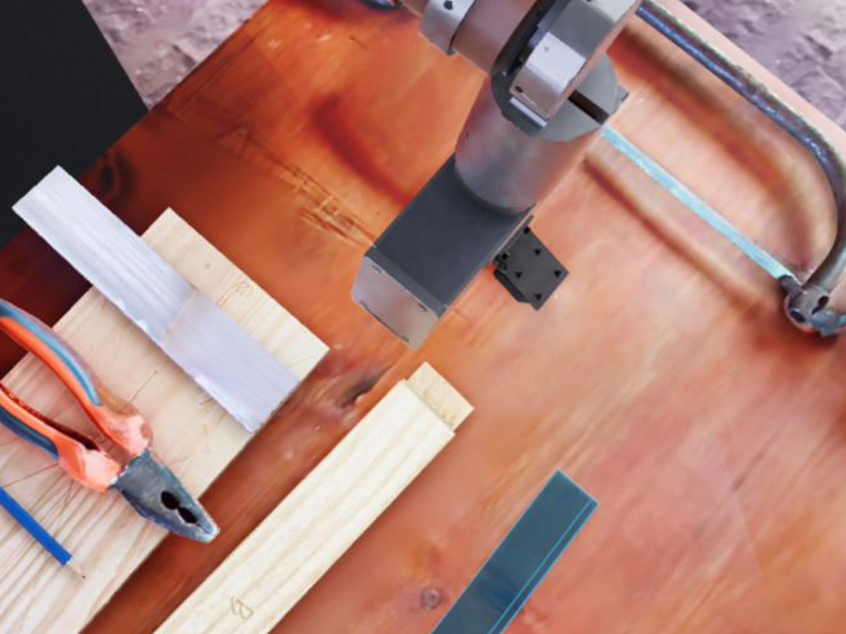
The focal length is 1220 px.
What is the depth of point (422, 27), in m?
0.428
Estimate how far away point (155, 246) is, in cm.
80.2
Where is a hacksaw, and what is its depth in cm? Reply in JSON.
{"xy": [810, 312], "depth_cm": 80.0}
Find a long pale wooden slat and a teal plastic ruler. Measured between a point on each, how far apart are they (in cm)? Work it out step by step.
Long pale wooden slat: at (284, 567), depth ≈ 73.8 cm
Teal plastic ruler: at (533, 542), depth ≈ 76.6 cm
Gap in the image plane ≈ 15.6 cm
Depth gap = 76.6 - 73.8 = 2.8 cm
Straight-line distance = √(gap in the image plane² + depth gap²) = √(15.6² + 2.8²) = 15.8 cm
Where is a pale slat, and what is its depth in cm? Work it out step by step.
Position in the image: (208, 332)
Opposite edges: (37, 184), (276, 407)
Apparent size = √((276 - 37)² + (407 - 184)²) = 327 px
Actual size ≈ 21.4 cm
Depth = focal length × actual size / apparent size = 1220 × 21.4 / 327 = 79.8 cm
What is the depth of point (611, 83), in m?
0.461
